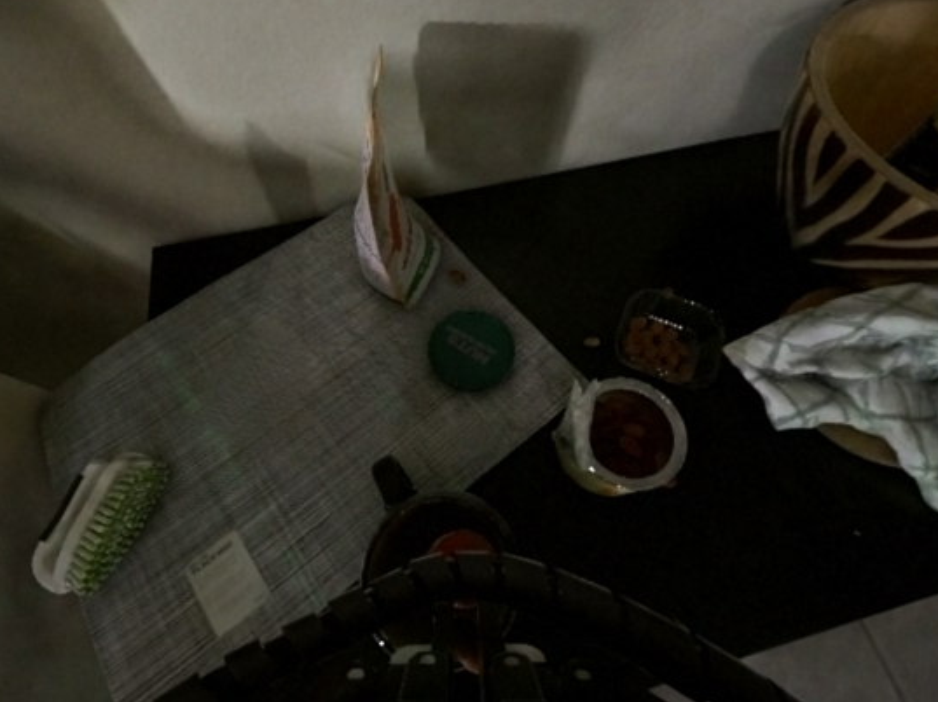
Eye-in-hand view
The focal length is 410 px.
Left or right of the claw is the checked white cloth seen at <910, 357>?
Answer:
right
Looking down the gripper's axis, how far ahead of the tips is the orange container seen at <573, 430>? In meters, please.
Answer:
0.148
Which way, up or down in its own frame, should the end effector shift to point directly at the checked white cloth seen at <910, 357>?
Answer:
up
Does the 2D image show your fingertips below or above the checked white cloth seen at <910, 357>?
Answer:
below
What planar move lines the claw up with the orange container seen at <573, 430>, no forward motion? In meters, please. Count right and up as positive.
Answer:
[0.084, 0.069]
